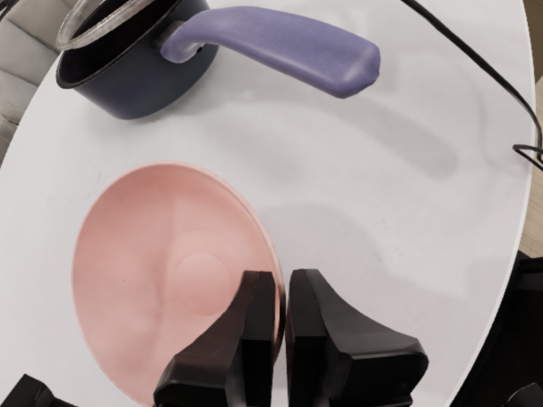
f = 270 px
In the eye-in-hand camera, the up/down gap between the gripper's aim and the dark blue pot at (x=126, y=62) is 13.0 centimeters up.
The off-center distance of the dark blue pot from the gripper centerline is 11.7 centimeters left.
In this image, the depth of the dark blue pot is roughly 15.9 centimeters.
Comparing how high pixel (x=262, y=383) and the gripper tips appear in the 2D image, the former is lower.
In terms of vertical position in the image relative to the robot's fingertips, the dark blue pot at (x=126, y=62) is further up.
